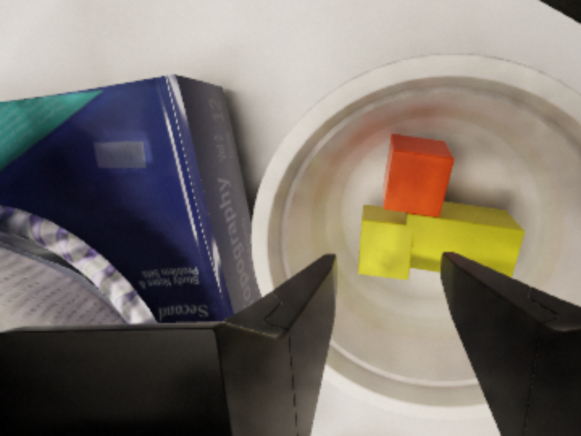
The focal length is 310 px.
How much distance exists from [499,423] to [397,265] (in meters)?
0.09

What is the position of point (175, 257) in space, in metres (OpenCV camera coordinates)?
(-0.050, 0.017, 0.173)

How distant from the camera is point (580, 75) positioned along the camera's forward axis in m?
0.12

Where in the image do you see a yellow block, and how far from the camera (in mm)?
[378, 246], 149 mm

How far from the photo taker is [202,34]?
0.18 metres

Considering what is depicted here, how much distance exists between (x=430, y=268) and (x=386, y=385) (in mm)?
58

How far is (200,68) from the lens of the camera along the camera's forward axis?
0.615ft

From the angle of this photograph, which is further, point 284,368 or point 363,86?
point 363,86

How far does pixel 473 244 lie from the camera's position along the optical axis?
13.2 centimetres

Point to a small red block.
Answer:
(415,191)

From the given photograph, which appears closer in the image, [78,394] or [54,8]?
[78,394]

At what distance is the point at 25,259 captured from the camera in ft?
0.50

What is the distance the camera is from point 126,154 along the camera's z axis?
16.3 centimetres

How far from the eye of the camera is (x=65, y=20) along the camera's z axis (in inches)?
8.19

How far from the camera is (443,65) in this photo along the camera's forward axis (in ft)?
0.30

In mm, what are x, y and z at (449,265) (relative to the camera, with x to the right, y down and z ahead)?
(52, 15, 89)

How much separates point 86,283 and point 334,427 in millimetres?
190

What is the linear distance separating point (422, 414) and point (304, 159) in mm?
126

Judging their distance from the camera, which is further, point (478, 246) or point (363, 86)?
point (478, 246)
